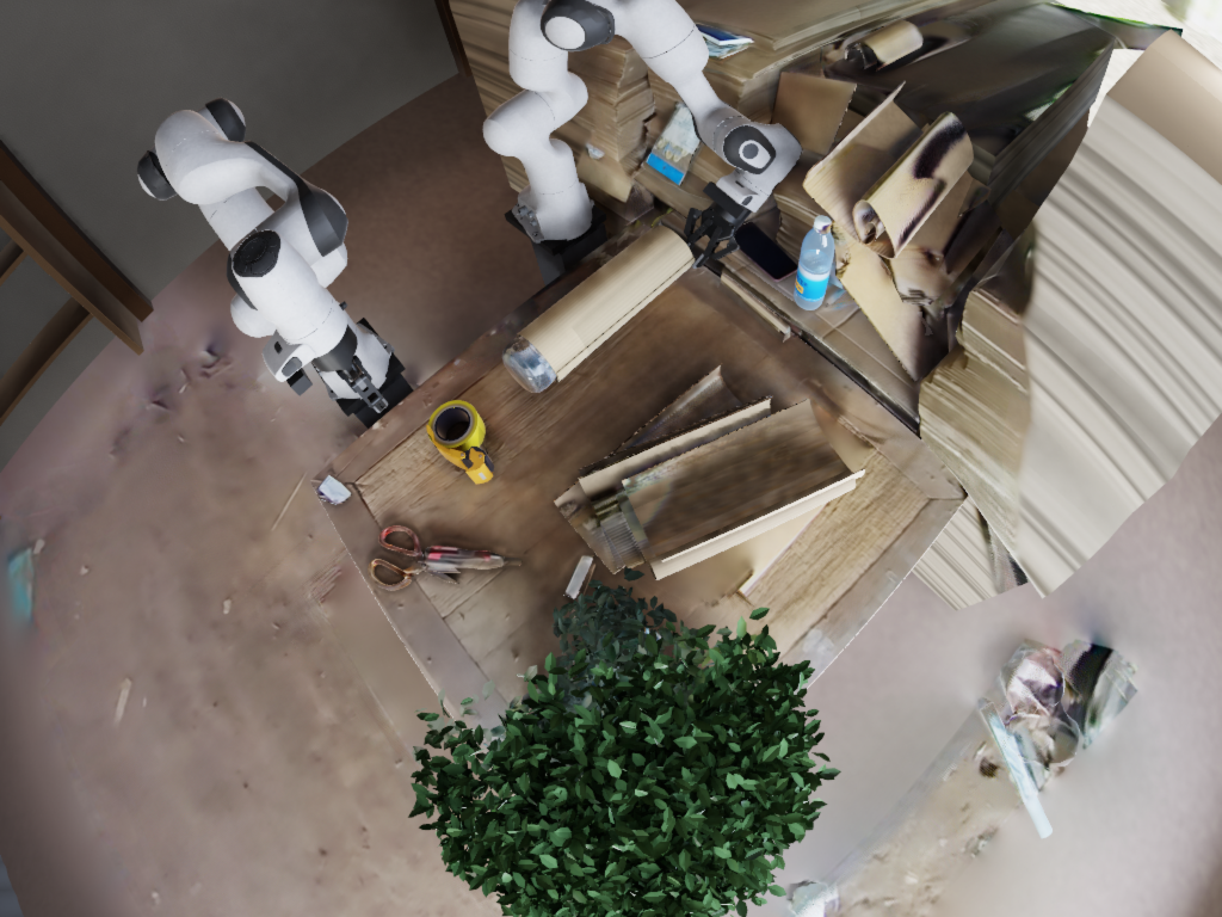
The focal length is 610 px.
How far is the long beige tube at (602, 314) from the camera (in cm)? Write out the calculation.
True size: about 12.2 cm
Edges: (577, 285), (616, 330)
Size in pixels = sqrt((616 - 577)^2 + (330 - 285)^2) = 60 px
Depth = focal length * true size / size in pixels = 610 * 12.2 / 60 = 124.0 cm
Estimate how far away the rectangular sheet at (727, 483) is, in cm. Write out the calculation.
True size: about 38.9 cm
Edges: (639, 522), (828, 440)
Size in pixels = sqrt((828 - 639)^2 + (522 - 440)^2) = 206 px
Depth = focal length * true size / size in pixels = 610 * 38.9 / 206 = 115.2 cm
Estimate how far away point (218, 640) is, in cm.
178.7
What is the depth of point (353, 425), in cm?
205.3
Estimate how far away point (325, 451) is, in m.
2.028
